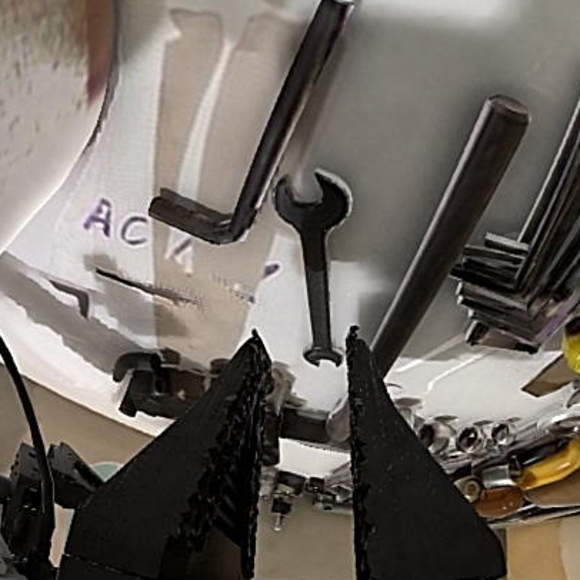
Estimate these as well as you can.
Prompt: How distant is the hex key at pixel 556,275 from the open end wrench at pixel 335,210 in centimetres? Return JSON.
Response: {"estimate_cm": 7.2}

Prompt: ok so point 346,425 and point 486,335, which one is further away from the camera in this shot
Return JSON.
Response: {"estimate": "point 346,425"}

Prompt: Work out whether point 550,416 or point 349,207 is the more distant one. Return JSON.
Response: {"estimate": "point 550,416"}

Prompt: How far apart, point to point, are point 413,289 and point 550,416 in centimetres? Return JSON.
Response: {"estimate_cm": 15.7}

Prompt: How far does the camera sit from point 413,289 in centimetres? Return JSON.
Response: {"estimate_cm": 12.6}

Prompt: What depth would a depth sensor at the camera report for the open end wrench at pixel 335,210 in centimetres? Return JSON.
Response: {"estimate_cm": 11.9}

